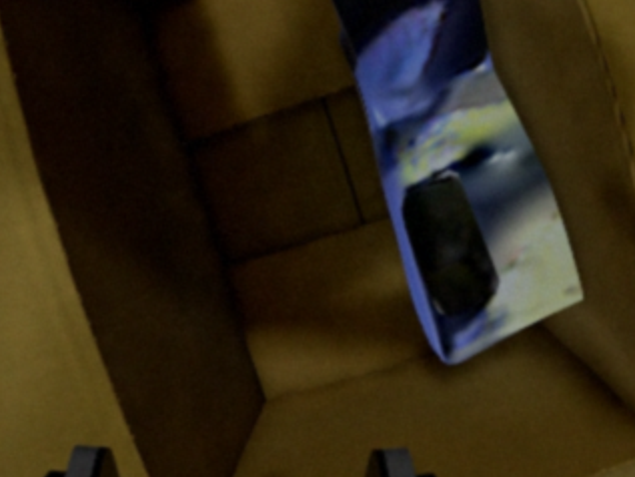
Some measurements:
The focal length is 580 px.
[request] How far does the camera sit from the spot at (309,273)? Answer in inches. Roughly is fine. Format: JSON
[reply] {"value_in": 16}
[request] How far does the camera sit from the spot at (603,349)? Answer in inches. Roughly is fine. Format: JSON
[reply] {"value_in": 11}
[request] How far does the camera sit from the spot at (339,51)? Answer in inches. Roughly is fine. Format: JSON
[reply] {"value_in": 15}
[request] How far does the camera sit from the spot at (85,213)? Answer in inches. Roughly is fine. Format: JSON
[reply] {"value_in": 9}
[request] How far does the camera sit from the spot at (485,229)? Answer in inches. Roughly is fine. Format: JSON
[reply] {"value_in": 12}
